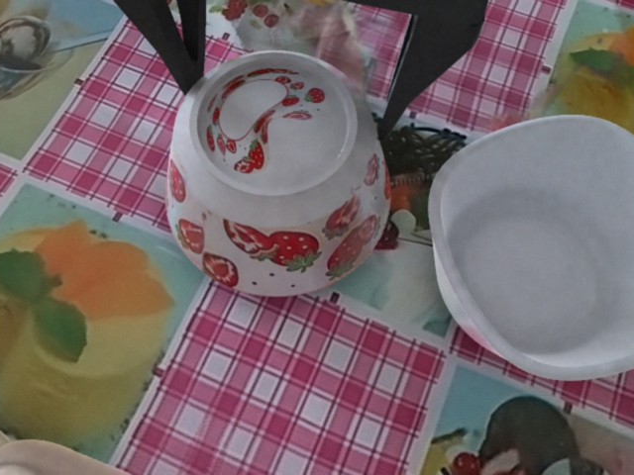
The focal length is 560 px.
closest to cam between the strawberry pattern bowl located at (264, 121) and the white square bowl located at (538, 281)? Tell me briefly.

Closer: the strawberry pattern bowl

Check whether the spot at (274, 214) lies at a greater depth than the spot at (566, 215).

Nope

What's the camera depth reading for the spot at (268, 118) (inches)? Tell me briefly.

9.0 inches or so.

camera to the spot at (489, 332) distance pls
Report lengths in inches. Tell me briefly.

8.5 inches, roughly.

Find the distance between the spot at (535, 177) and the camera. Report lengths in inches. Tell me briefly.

Roughly 11.1 inches.

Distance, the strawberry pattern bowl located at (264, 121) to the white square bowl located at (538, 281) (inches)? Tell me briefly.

~6.3 inches

